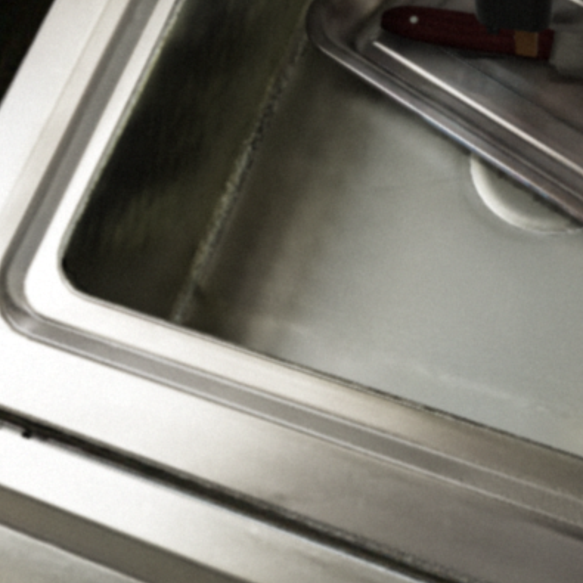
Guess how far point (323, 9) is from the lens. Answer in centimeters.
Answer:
83.2 centimetres
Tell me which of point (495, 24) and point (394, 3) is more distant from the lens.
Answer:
point (394, 3)
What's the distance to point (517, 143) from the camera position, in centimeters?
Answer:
80.5 centimetres
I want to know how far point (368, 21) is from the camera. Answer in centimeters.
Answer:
85.9 centimetres
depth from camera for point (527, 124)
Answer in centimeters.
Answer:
80.7 centimetres
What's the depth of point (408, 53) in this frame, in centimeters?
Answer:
84.3 centimetres
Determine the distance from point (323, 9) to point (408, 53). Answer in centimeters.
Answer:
6.5 centimetres
